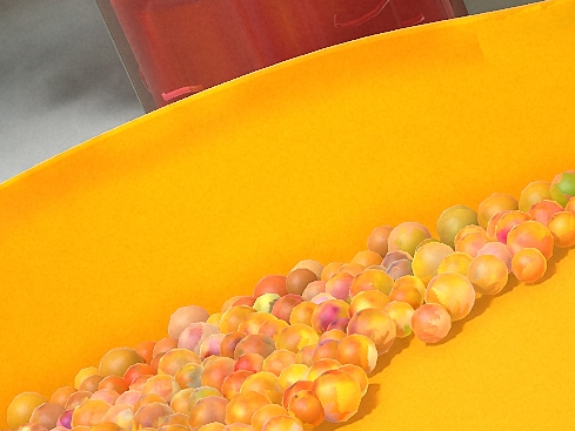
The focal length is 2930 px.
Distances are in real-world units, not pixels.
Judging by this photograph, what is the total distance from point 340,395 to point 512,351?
33 mm

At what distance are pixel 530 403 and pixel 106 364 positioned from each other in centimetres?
11.7

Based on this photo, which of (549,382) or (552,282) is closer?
(549,382)

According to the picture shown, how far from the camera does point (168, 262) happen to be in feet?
2.04

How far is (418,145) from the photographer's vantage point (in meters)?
0.61

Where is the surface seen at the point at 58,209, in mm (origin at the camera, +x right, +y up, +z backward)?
(-48, 1, -617)

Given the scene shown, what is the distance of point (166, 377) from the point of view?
1.923 ft

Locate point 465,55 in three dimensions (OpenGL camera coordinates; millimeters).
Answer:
(36, 33, -602)

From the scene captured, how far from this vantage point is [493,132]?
1.990ft

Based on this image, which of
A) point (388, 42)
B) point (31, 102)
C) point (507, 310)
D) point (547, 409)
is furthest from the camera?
point (31, 102)

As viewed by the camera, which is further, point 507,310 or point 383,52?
point 383,52

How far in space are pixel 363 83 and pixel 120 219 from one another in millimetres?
59

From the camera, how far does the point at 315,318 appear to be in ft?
1.93

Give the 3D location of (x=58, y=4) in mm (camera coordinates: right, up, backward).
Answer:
(-78, 72, -992)

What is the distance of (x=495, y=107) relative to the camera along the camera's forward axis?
23.78 inches

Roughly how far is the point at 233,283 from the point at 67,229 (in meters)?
0.04

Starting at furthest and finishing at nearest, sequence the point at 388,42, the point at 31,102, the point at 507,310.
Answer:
1. the point at 31,102
2. the point at 388,42
3. the point at 507,310

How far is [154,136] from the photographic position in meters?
0.62

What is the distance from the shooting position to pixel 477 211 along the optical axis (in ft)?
2.02

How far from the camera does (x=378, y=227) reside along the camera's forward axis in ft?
2.04

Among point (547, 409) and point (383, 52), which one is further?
point (383, 52)

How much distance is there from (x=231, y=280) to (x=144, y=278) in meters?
0.02

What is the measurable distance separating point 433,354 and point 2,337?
3.94 inches
